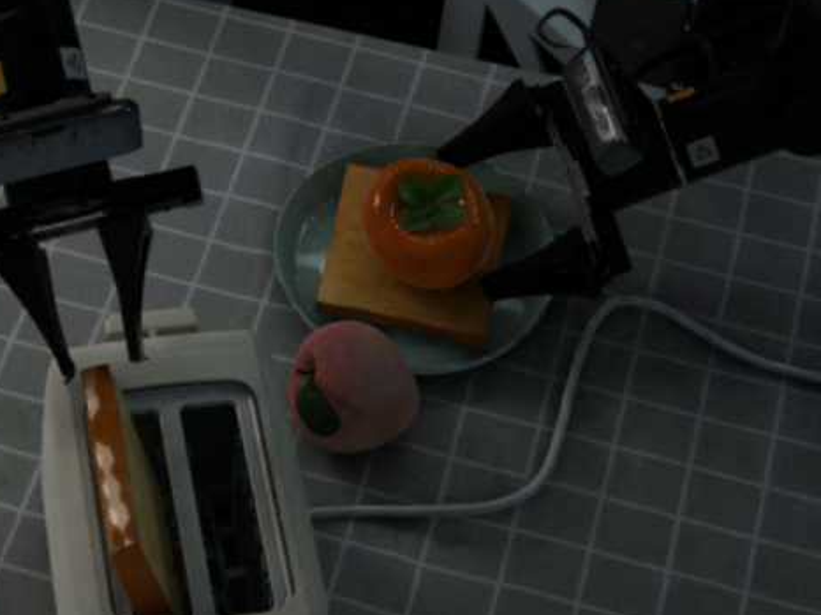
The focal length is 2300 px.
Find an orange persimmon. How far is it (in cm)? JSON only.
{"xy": [423, 231], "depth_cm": 144.0}
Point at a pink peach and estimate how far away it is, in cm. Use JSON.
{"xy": [355, 406], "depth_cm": 137.0}
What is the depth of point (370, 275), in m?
1.48
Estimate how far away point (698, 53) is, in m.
1.59
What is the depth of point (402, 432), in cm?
143.1
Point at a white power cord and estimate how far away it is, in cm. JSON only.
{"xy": [372, 510], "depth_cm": 138.8}
